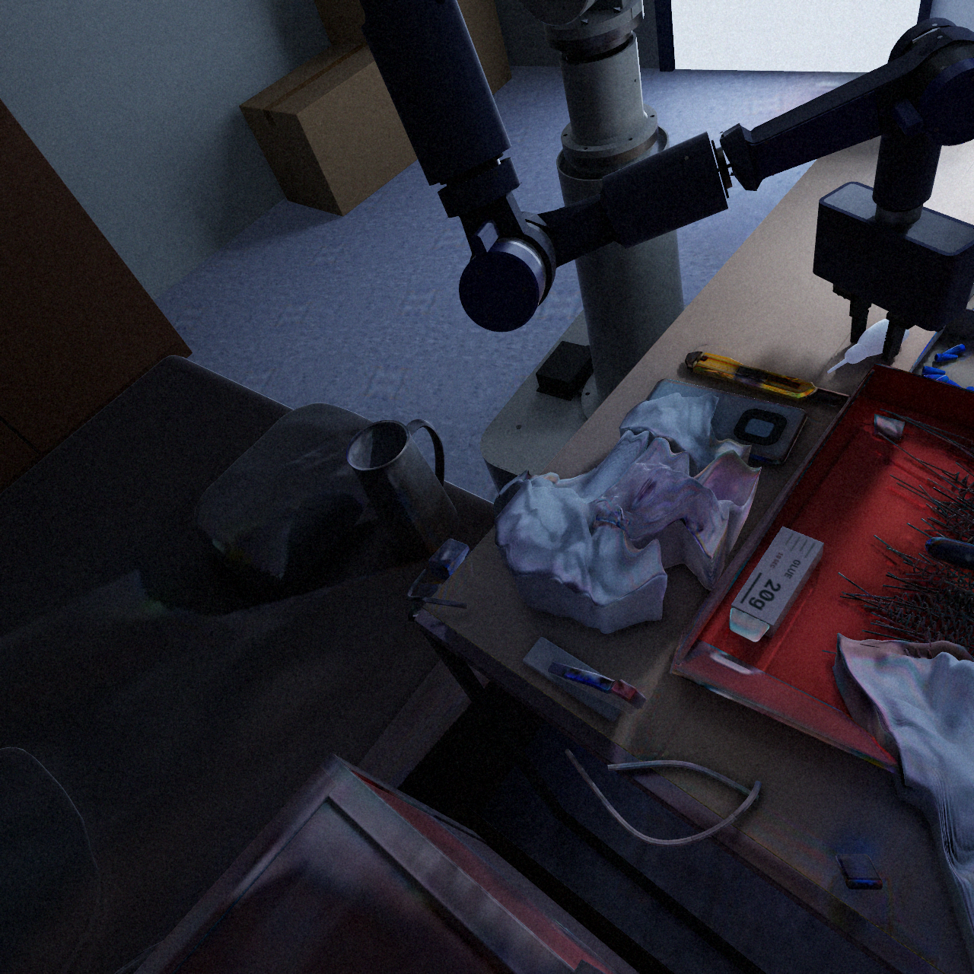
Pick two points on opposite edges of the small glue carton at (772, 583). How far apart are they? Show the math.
Actual size ≈ 4.3 cm
Edges: (752, 571), (796, 598)
Size in the image = √((796 − 752)² + (598 − 571)²) = 52 px
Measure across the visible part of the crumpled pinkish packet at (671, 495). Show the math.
Actual size ≈ 12.1 cm
Edges: (623, 473), (741, 529)
Size in the image = √((741 − 623)² + (529 − 473)²) = 131 px
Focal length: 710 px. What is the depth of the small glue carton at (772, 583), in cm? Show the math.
Distance = focal length × actual size ÷ size in the image = 710 × 4.3 ÷ 52 = 58.7 cm
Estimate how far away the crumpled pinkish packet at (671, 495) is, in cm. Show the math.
Distance = focal length × actual size ÷ size in the image = 710 × 12.1 ÷ 131 = 65.6 cm
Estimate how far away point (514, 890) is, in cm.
55.6
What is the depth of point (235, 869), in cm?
45.3
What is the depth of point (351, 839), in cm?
44.8
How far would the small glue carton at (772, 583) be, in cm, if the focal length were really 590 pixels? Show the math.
Distance = focal length × actual size ÷ size in the image = 590 × 4.3 ÷ 52 = 48.8 cm
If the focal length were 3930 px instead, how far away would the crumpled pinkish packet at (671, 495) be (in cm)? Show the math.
Distance = focal length × actual size ÷ size in the image = 3930 × 12.1 ÷ 131 = 363.0 cm
